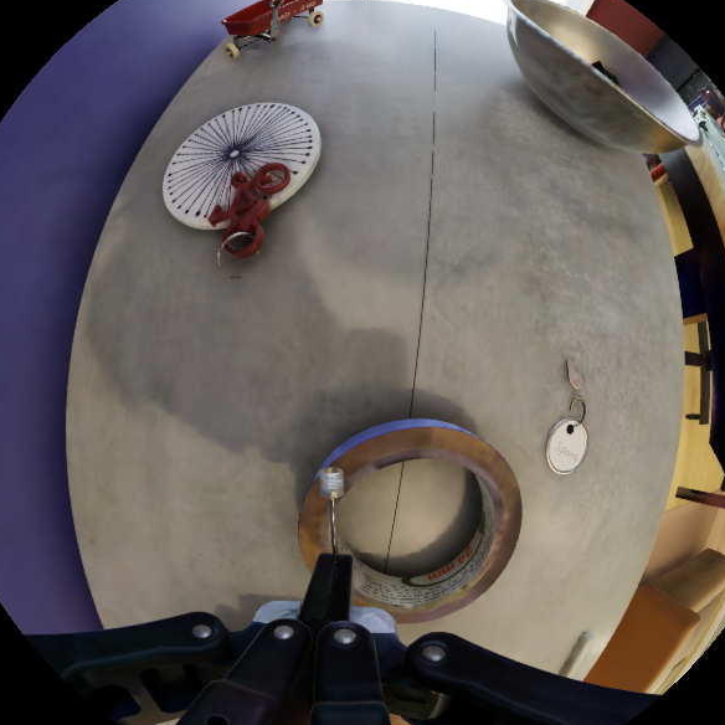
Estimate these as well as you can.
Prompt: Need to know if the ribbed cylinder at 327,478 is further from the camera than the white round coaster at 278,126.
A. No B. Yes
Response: A. No

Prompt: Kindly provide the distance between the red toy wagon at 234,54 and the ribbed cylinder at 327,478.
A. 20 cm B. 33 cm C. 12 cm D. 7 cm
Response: B. 33 cm

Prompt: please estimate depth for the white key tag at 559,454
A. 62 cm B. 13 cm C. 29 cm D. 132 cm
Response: B. 13 cm

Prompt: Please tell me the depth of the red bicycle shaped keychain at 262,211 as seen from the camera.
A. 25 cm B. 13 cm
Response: B. 13 cm

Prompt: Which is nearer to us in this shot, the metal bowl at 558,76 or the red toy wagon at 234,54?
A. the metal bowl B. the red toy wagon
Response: A. the metal bowl

